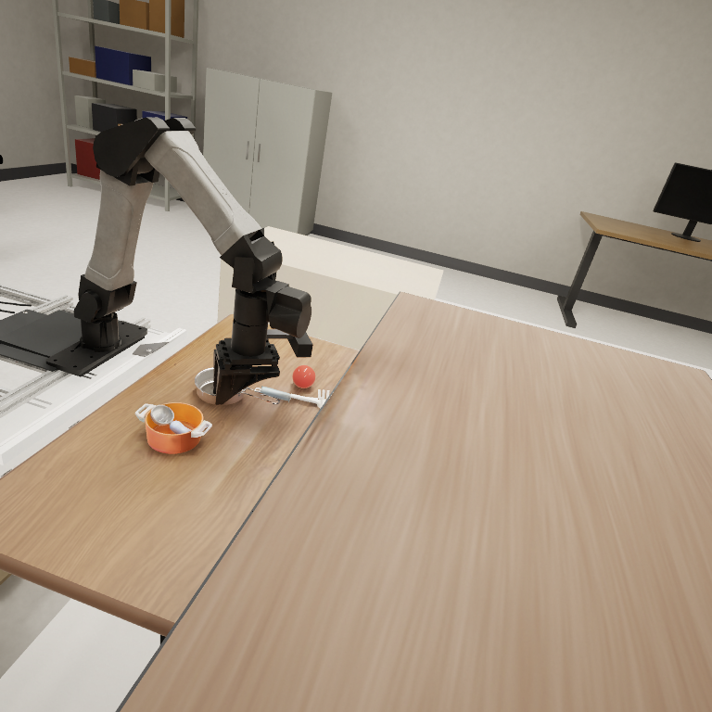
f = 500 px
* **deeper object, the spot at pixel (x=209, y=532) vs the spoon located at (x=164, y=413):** The spoon located at (x=164, y=413)
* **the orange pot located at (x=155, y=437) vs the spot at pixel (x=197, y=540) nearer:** The spot at pixel (x=197, y=540)
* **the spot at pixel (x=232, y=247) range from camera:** 745 mm
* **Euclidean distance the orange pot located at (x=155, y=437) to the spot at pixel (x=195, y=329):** 1998 mm
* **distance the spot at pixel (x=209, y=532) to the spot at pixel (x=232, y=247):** 401 mm
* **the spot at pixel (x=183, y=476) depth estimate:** 729 mm
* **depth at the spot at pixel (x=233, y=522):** 673 mm
